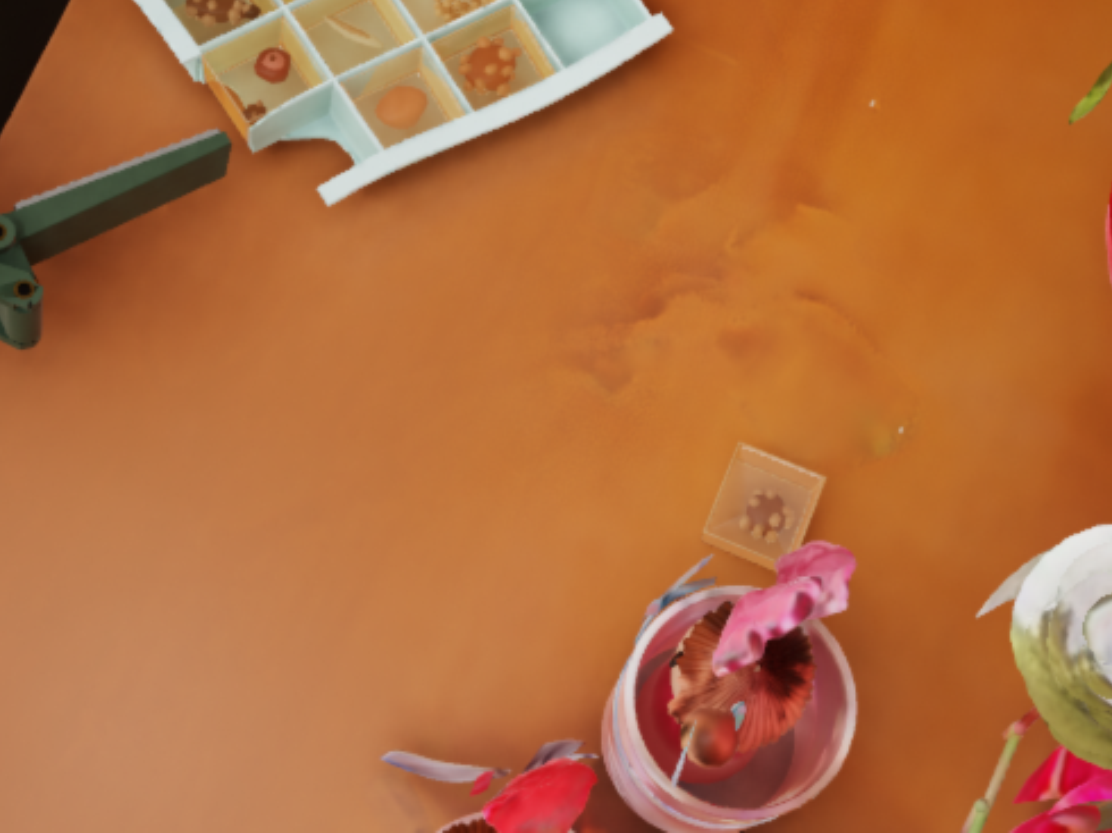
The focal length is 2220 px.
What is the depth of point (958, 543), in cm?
70.0
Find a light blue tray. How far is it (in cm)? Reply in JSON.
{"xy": [591, 41], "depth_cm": 74.9}
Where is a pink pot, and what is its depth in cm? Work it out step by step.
Position in the image: (715, 695)
Endpoints: (615, 686), (854, 686)
Apparent span = 854 − 615 = 239 px
Physical span ≈ 6.6 cm
Distance from the camera = focal length × physical span / apparent span = 2220 × 6.6 / 239 = 61.3 cm
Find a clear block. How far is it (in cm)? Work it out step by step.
Position in the image: (389, 103)
Endpoints: (363, 118), (444, 78)
Apparent span = √((444 − 363)² + (118 − 78)²) = 90 px
Physical span ≈ 3.1 cm
Distance from the camera = focal length × physical span / apparent span = 2220 × 3.1 / 90 = 76.5 cm
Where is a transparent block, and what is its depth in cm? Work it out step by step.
Position in the image: (343, 37)
Endpoints: (313, 45), (394, 4)
Apparent span = √((394 − 313)² + (45 − 4)²) = 91 px
Physical span ≈ 3.1 cm
Distance from the camera = focal length × physical span / apparent span = 2220 × 3.1 / 91 = 75.6 cm
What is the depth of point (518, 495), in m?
0.70
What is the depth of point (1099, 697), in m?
0.42
